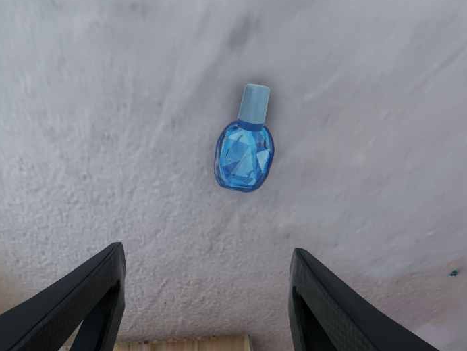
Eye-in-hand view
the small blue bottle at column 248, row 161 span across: 3.0cm.
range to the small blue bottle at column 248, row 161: 13.8cm.
